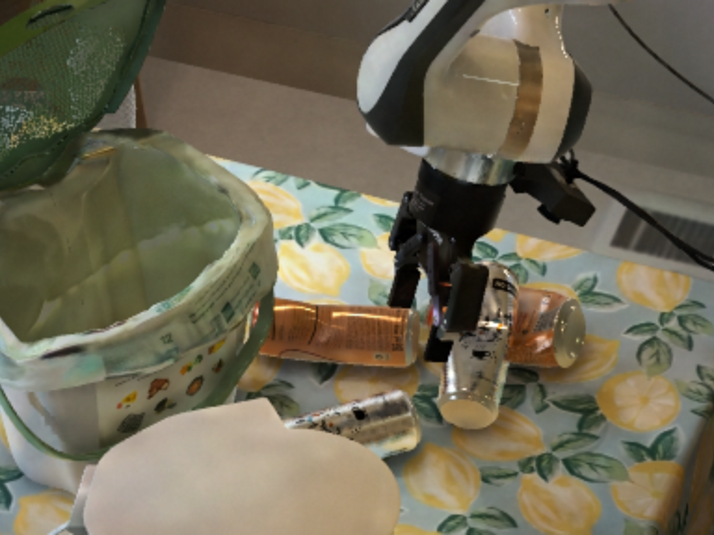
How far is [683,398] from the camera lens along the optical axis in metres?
2.551

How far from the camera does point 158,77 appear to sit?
4.170 m

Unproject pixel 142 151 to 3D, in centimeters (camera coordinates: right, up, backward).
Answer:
(-19.1, 10.3, -247.4)

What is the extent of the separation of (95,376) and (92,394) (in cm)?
4.9

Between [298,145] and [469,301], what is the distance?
173.3cm

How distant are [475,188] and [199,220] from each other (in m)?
0.298

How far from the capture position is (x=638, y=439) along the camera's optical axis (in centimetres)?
251.3

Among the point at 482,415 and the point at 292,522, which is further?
the point at 482,415

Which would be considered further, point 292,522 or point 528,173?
point 528,173

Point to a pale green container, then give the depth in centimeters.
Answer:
(138, 251), 254.0 centimeters

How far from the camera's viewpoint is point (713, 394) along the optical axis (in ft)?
8.382

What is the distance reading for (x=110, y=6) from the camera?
7.796 feet

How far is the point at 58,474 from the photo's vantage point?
2453mm

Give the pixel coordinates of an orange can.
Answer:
(359, 333)

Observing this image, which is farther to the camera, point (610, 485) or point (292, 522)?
point (610, 485)

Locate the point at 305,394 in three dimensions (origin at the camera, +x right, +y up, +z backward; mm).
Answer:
(-47, -117, -2563)

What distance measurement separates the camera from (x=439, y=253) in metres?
2.359

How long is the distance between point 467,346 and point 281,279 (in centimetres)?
24.4

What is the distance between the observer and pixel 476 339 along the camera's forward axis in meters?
2.528
